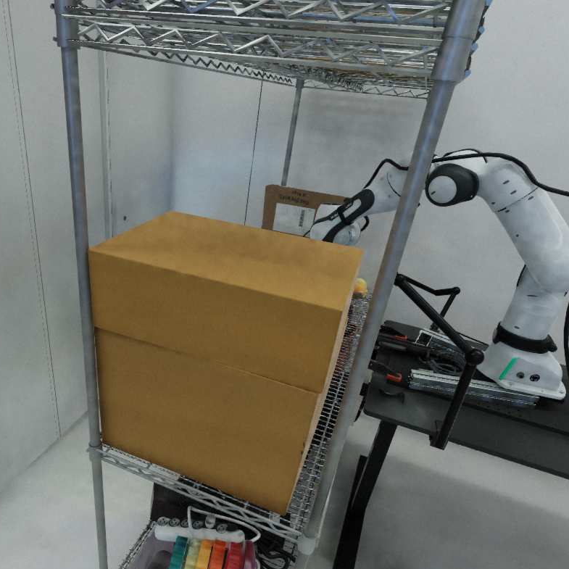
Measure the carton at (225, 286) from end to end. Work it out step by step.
Physical size ≈ 44.6 cm
Opposite edges: (91, 247), (344, 322)
Size in the image = √((344 - 91)² + (322 - 247)²) = 264 px
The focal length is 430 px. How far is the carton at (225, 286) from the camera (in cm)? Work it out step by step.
Distance = focal length · physical size / size in the image = 430 · 44.6 / 264 = 72.6 cm
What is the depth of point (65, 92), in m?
0.641
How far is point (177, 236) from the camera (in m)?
0.855
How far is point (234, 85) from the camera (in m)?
1.853
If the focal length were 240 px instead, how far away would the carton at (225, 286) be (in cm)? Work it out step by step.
Distance = focal length · physical size / size in the image = 240 · 44.6 / 264 = 40.5 cm
